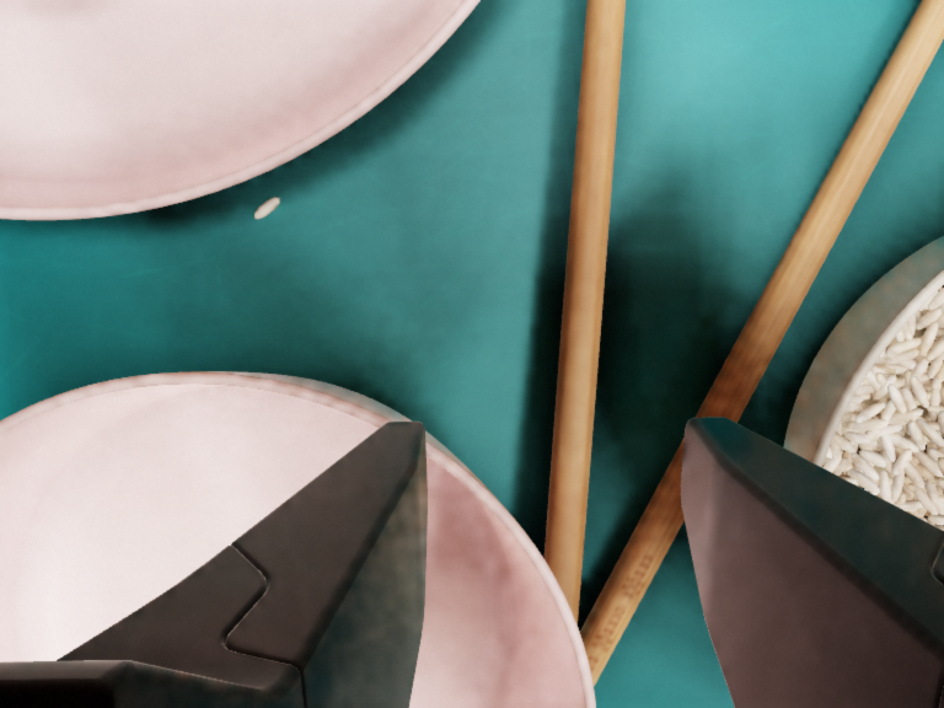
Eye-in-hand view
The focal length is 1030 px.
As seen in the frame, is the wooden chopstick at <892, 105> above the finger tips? Yes.
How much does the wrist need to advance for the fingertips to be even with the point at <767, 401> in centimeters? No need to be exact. 8 centimetres.
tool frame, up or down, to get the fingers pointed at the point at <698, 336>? Down.
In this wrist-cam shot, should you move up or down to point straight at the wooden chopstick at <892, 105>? Up.
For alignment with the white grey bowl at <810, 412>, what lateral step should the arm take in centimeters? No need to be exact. 5 centimetres right.
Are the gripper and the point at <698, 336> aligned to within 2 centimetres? No.
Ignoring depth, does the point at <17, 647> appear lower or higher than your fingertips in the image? Lower.
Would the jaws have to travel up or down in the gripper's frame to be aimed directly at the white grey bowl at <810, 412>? Down.
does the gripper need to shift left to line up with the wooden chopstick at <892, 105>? No.
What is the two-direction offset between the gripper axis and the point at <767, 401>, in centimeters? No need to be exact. 5 centimetres right / 3 centimetres down.
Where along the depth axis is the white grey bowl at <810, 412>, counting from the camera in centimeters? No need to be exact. 16 centimetres.
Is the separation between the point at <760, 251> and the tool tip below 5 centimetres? No.
